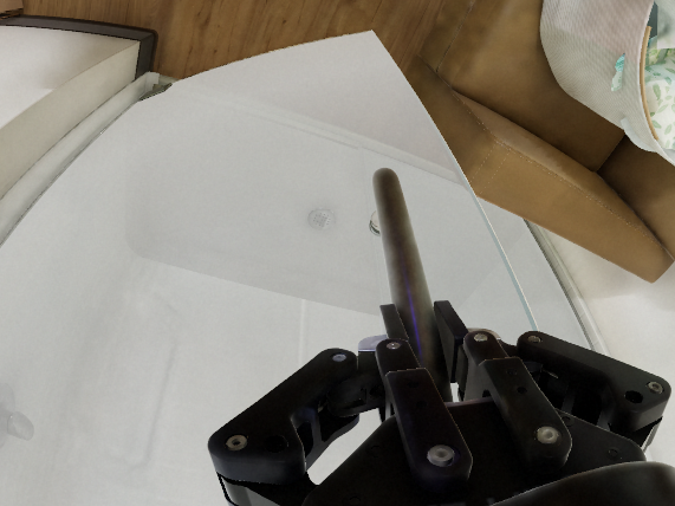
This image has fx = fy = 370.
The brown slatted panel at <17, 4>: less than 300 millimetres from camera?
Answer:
No
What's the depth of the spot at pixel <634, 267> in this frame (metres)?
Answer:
The depth is 0.693 metres.
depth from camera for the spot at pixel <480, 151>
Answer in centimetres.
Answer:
I'd estimate 54.0 centimetres.
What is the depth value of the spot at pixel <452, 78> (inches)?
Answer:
I'd say 27.4 inches.
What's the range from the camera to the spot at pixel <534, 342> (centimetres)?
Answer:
Approximately 11.3 centimetres.
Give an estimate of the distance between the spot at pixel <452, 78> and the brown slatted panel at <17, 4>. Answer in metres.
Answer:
That's roughly 1.465 metres.
